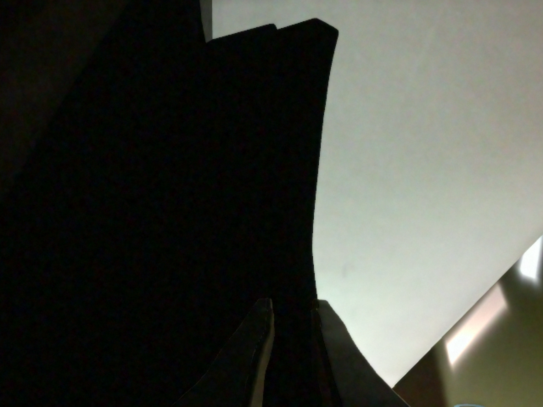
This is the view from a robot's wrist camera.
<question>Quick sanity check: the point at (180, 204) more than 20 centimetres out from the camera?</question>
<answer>no</answer>
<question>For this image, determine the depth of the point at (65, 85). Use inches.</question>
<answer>3.6 inches</answer>
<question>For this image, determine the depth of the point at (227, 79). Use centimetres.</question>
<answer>18.3 centimetres</answer>
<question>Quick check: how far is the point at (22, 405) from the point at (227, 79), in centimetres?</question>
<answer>14.3 centimetres</answer>
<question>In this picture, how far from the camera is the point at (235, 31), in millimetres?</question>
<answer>275 millimetres</answer>
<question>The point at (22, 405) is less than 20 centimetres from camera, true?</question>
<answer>yes</answer>
